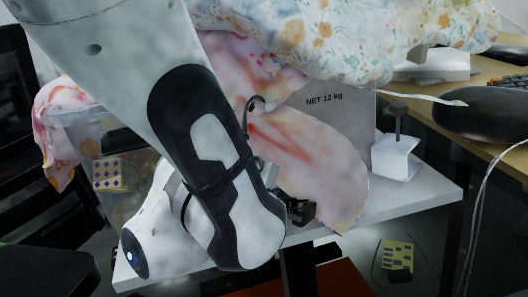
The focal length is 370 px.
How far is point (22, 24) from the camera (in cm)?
23.2
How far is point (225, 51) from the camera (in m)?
0.55
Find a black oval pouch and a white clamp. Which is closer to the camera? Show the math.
Black oval pouch: at (515, 120), depth ≈ 61.7 cm
White clamp: at (392, 145), depth ≈ 75.1 cm
Comparison: 61.7 < 75.1
Answer: black oval pouch
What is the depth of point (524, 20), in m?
0.77
